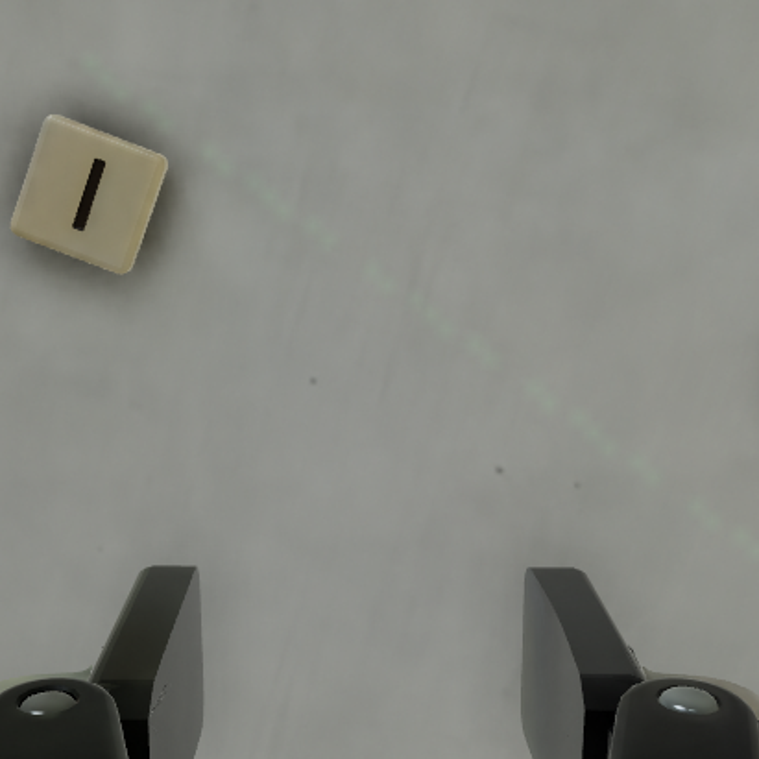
You're trying to reach the surface at (438, 13). Move left or right?
Answer:
Right!
To center the gripper's aim on the surface at (296, 213), which vertical direction in the camera picture?
Answer:
The gripper should go up.
How far should the end effector advance along its axis to be level with the surface at (296, 213)?
Answer:
Roughly 0.046 meters.
How far must I push the gripper forward so the fingertips line up with the surface at (438, 13)?
Answer:
0.046 meters in the pointing direction.
Vertical misalignment, gripper frame, to the surface at (438, 13): how much and which way?
Answer:
Looks like 0.081 meters up.
